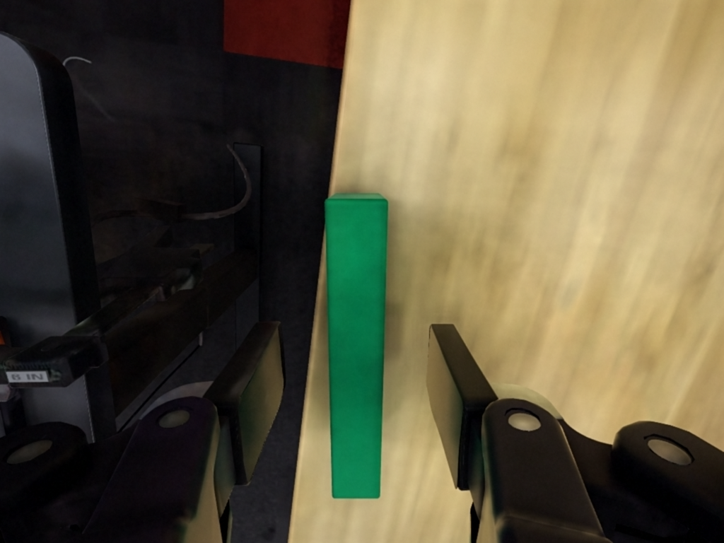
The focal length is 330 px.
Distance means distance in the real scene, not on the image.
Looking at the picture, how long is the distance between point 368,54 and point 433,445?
137 mm

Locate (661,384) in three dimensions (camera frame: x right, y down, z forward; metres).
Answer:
(0.111, 0.042, 0.123)

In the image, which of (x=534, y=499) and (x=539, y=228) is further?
(x=539, y=228)

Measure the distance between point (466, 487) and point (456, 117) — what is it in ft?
0.311

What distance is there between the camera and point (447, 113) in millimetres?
97

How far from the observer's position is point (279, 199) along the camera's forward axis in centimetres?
91.0

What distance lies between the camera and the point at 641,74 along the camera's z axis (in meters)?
0.095

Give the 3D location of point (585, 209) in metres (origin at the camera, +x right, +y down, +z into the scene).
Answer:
(0.071, -0.020, 0.105)

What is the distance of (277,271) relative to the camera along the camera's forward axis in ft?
3.174

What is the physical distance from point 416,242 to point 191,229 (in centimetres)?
96.4

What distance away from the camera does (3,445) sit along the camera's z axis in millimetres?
49

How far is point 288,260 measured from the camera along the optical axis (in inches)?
37.74

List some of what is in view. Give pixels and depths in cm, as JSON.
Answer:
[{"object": "green block", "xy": [362, 259], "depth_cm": 8.0}]

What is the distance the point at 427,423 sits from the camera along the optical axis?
12.8cm

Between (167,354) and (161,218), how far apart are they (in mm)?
195

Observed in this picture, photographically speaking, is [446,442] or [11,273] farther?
[11,273]

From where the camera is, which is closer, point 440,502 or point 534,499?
point 534,499

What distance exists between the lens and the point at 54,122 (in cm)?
18.5
